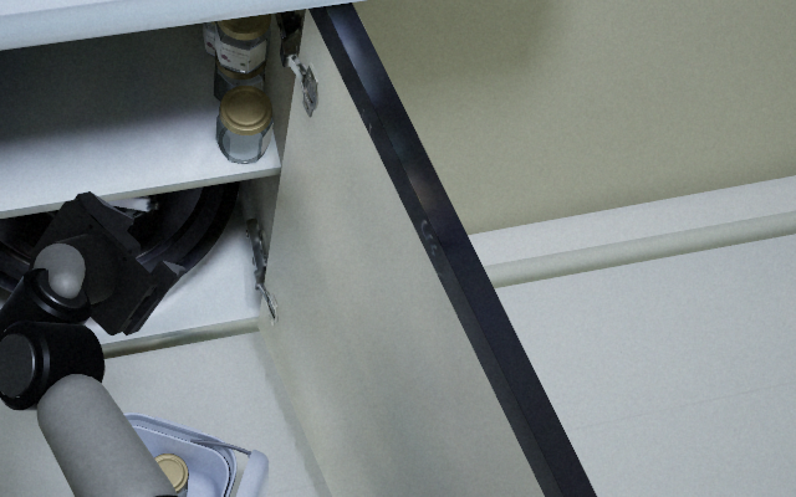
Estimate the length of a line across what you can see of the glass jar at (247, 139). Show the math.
True size ≈ 5.0 cm
Edge pixels: (216, 139), (271, 140)
Apparent size = √((271 - 216)² + (140 - 139)²) = 55 px
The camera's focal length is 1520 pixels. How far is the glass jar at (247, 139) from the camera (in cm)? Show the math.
Depth = focal length · true size / apparent size = 1520 · 5.0 / 55 = 138.2 cm
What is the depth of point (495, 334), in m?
1.002
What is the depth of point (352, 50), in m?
1.073
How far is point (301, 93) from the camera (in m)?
1.223
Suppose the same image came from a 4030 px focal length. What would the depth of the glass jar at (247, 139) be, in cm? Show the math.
Depth = focal length · true size / apparent size = 4030 · 5.0 / 55 = 366.4 cm
